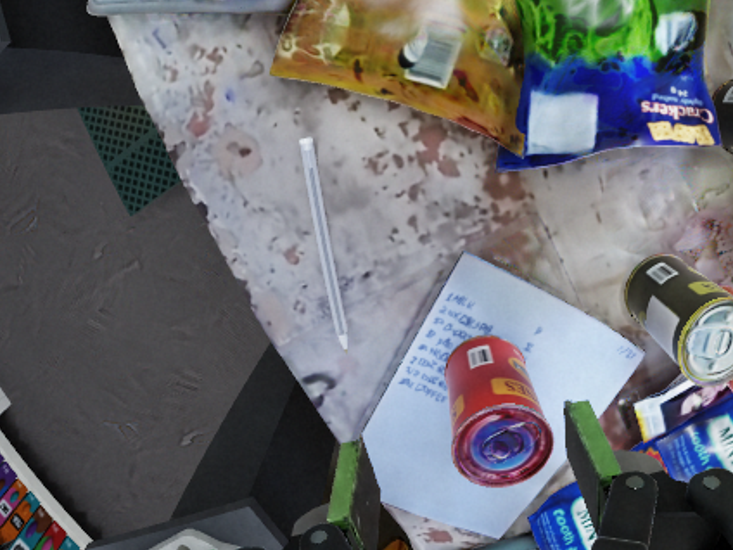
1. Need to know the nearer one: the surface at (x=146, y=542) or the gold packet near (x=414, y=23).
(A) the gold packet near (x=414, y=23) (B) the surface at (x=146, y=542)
(A) the gold packet near (x=414, y=23)
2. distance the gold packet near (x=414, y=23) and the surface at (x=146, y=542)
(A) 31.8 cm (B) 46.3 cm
(B) 46.3 cm
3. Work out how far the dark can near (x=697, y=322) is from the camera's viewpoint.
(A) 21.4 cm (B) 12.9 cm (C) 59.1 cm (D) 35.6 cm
(A) 21.4 cm
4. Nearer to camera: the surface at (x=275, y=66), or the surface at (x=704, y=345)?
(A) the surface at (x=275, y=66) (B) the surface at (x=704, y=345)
(B) the surface at (x=704, y=345)
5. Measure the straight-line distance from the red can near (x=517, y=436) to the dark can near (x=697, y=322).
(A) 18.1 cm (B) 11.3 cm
(B) 11.3 cm
